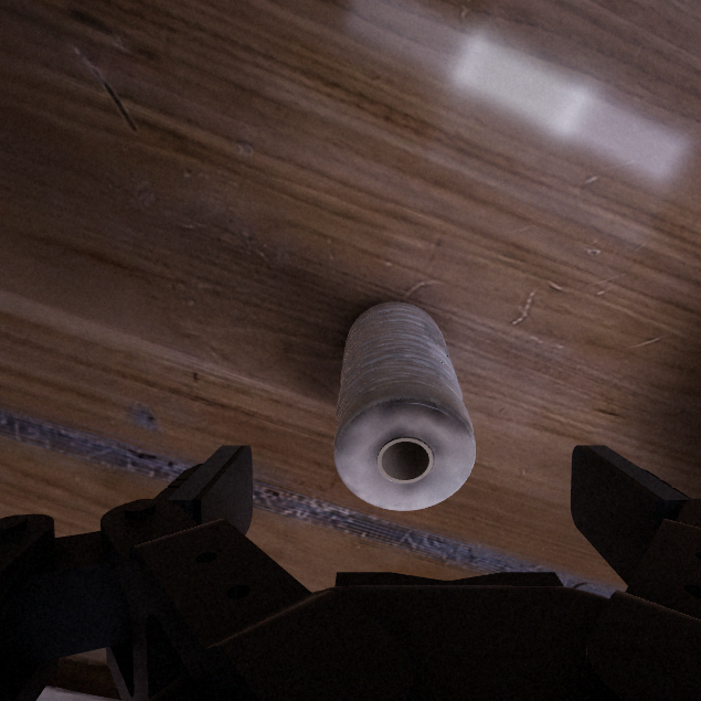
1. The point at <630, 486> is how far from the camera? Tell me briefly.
Estimated at 9.6 centimetres.
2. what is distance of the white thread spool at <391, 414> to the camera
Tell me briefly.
Roughly 16.3 centimetres from the viewpoint.
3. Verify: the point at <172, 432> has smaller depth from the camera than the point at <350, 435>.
No.
